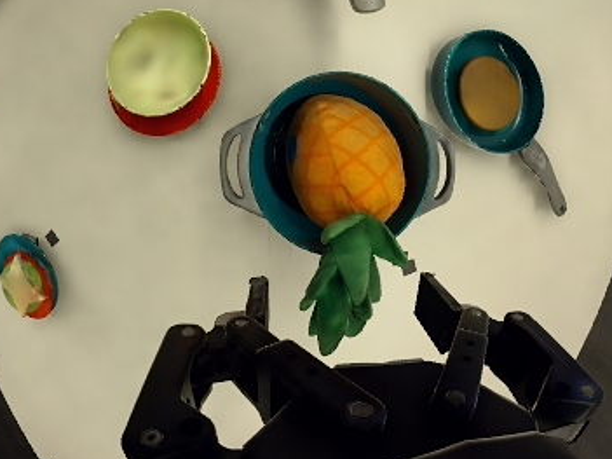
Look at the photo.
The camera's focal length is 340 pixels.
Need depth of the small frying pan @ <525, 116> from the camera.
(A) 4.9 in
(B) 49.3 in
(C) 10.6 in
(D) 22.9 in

C

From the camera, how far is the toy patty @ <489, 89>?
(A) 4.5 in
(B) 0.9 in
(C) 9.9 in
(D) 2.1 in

C

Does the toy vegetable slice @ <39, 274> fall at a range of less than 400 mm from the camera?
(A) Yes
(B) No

A

